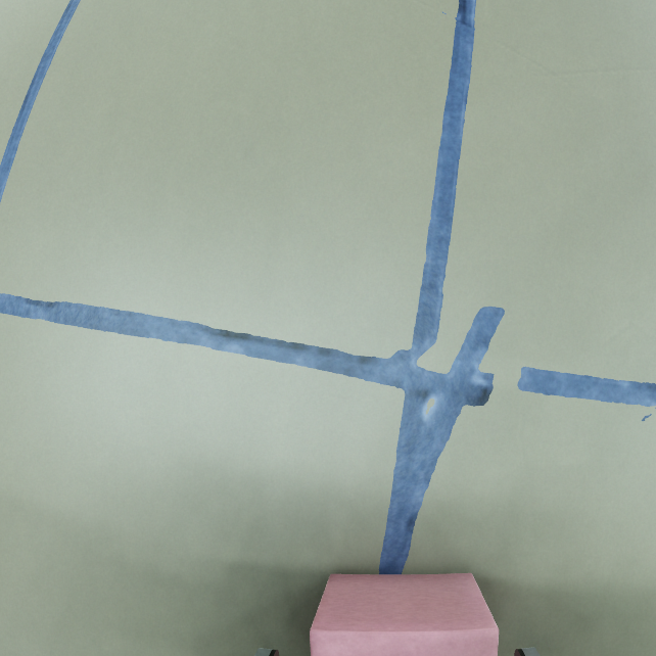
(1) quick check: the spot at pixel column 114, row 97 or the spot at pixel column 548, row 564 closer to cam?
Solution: The spot at pixel column 548, row 564
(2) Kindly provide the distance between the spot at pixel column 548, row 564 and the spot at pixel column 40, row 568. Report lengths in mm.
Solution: Approx. 238 millimetres
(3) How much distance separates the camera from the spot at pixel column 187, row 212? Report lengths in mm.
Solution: Approx. 230 millimetres
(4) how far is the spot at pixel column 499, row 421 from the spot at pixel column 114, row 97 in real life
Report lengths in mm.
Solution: Approx. 247 millimetres
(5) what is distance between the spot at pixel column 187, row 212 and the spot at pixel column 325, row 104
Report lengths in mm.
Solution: Approx. 80 millimetres
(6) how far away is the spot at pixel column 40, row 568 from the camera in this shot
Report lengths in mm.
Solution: Approx. 216 millimetres
